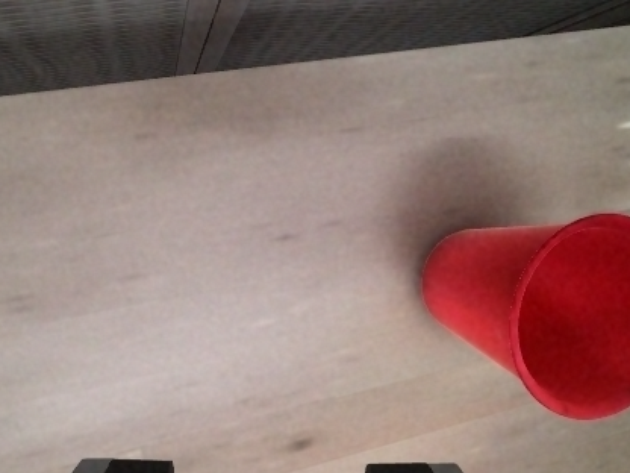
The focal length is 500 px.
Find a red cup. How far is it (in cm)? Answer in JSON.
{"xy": [589, 302], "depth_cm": 22.0}
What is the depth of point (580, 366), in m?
0.208
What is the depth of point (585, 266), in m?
0.218
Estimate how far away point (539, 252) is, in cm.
17.2
